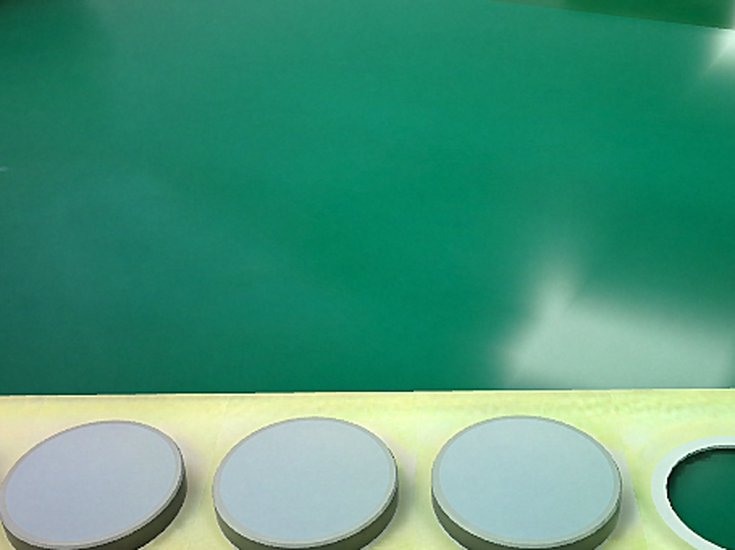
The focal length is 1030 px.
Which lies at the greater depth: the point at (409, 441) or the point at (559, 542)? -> point at (409, 441)
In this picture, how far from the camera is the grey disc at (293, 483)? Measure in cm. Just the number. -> 14.8
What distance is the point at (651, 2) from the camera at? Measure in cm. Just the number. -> 40.2
